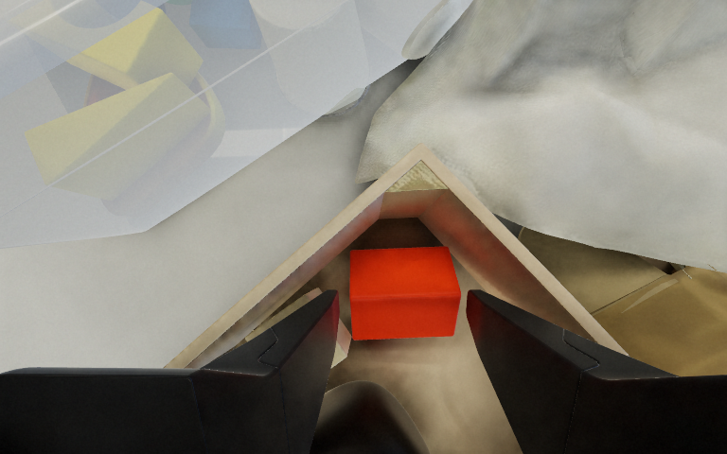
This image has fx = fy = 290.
**Which one's nearer, the white cylinder located at 348,99 or the red block located at 433,298? Use a full sentence.**
Between the white cylinder located at 348,99 and the red block located at 433,298, the one more in the foreground is the red block.

**Which one's nearer, the spot at pixel 348,414 or the spot at pixel 181,231? Use a full sentence.**
Between the spot at pixel 348,414 and the spot at pixel 181,231, the one more in the foreground is the spot at pixel 348,414.

**Which one's nearer, the spot at pixel 9,436 or the spot at pixel 600,68? Use a full sentence.**
Between the spot at pixel 9,436 and the spot at pixel 600,68, the one more in the foreground is the spot at pixel 9,436.

**Which one's nearer, the spot at pixel 537,115 or the spot at pixel 417,360? Use a full sentence.**
Between the spot at pixel 537,115 and the spot at pixel 417,360, the one more in the foreground is the spot at pixel 537,115.

**Is the camera more than 0.078 meters away from the spot at pixel 336,371? (Y/N)**
Y

**How far off is the white cylinder located at 348,99 from the spot at pixel 9,436? Use a full sentence.**
The estimated distance from the white cylinder located at 348,99 to the spot at pixel 9,436 is 0.148 meters.

